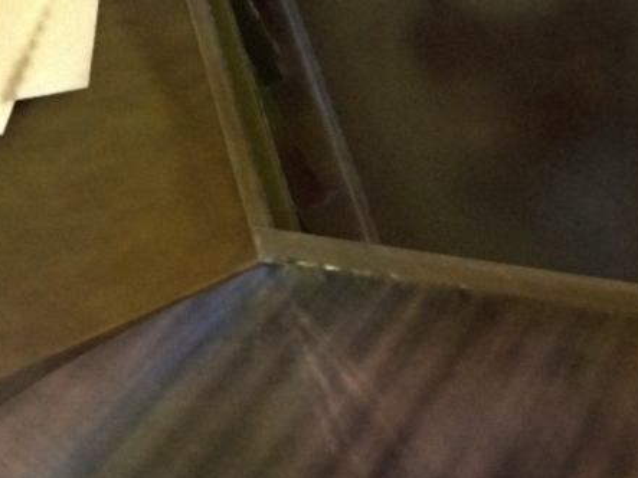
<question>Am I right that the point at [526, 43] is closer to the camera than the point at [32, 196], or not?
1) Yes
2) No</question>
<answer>2</answer>
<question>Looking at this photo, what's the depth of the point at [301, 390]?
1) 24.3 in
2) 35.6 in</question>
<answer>1</answer>
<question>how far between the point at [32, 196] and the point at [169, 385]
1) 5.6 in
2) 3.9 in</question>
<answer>2</answer>
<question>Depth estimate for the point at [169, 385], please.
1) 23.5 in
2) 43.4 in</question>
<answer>1</answer>
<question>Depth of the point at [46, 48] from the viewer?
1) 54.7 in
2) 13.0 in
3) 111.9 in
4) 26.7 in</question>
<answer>4</answer>
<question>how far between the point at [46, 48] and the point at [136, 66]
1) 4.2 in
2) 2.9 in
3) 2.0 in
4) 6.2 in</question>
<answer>3</answer>
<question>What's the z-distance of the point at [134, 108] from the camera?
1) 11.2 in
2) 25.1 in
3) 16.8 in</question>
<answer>2</answer>
